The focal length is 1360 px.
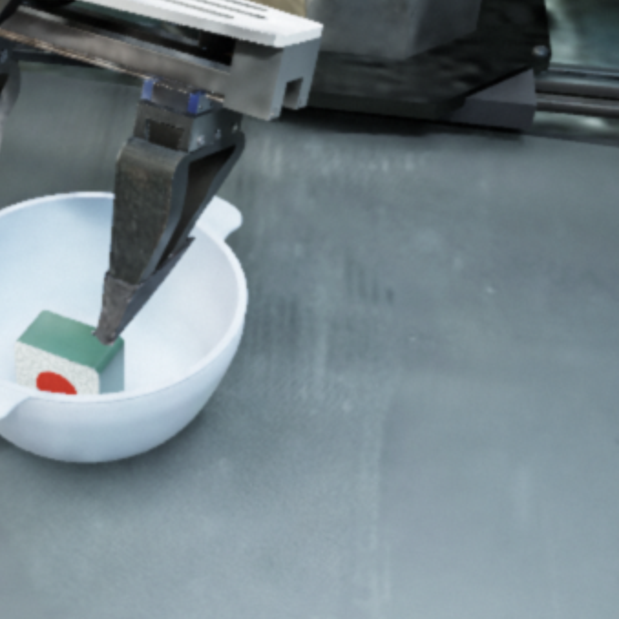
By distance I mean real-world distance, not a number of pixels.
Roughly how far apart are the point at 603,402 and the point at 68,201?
23.6 cm

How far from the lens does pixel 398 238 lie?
641 millimetres

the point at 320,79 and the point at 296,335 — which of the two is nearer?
the point at 296,335

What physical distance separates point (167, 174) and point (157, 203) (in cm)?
1.2

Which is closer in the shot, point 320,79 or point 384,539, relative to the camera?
point 384,539

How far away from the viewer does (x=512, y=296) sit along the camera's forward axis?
24.30 inches

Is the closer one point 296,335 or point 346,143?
point 296,335

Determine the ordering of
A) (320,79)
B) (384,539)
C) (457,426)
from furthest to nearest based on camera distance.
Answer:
(320,79) > (457,426) > (384,539)

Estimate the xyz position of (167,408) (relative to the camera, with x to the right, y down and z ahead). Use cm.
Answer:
(-5.1, 3.6, 48.9)

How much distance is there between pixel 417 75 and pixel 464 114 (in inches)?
1.20

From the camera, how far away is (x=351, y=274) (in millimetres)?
618

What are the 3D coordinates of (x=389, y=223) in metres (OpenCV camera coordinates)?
(0.038, -0.041, 0.649)

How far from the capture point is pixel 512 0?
754 millimetres

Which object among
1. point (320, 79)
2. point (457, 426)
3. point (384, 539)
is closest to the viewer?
point (384, 539)

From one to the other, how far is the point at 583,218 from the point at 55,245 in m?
0.258

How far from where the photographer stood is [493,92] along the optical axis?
0.689 m

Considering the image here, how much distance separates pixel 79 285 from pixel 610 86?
312 mm

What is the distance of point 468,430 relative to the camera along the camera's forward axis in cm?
55.3

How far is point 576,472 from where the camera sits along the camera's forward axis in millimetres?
541

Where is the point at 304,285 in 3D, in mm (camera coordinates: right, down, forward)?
(-3, -11, 610)

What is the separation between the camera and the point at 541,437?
553mm

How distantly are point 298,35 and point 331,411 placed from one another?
19.7cm

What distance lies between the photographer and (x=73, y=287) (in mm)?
578
